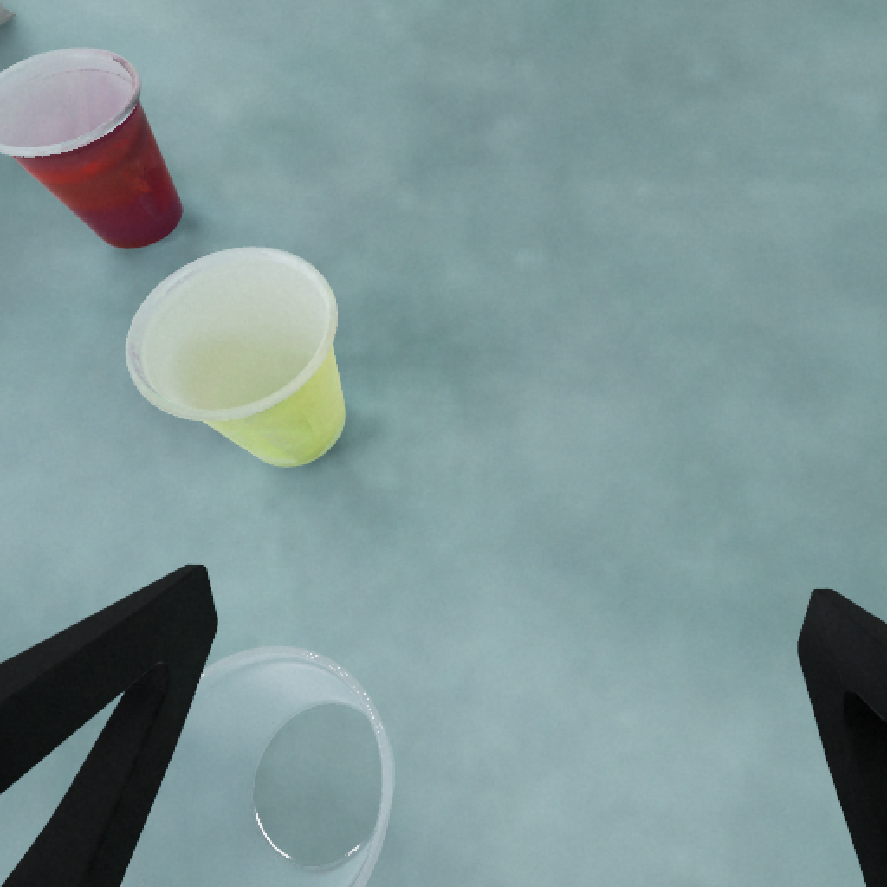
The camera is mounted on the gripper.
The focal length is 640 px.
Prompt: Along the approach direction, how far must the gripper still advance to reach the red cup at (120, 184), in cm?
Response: ~23.6 cm.

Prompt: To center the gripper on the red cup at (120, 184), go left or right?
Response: Left.

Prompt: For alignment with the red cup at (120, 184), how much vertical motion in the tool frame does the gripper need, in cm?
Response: 3.1 cm up.

